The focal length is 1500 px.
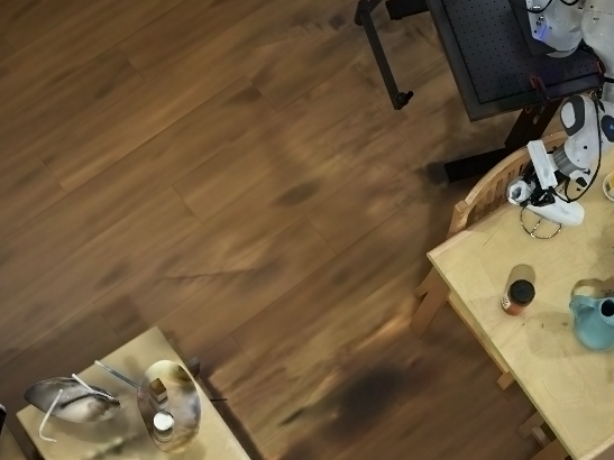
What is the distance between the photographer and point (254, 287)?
5077 millimetres

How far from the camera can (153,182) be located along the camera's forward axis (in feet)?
16.959

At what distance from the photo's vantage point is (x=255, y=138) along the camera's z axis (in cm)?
525.4

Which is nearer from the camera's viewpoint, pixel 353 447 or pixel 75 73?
pixel 353 447

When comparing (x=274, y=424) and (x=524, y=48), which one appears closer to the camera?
(x=524, y=48)

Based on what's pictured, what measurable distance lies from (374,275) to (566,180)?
1.366 m

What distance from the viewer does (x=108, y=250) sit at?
16.653 ft

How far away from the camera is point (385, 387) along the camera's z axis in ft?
16.417

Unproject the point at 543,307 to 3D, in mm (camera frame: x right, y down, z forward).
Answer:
(689, 227, 4365)

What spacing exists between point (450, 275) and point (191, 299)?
1.054 metres

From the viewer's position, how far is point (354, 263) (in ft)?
16.852

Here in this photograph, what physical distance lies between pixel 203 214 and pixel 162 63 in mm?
584

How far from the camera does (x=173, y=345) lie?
4857 millimetres

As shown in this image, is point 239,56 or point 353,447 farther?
point 239,56

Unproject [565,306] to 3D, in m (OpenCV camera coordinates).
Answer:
(0.752, 0.224, 4.372)

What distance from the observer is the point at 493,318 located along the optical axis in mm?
4342

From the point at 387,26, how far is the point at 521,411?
4.825ft
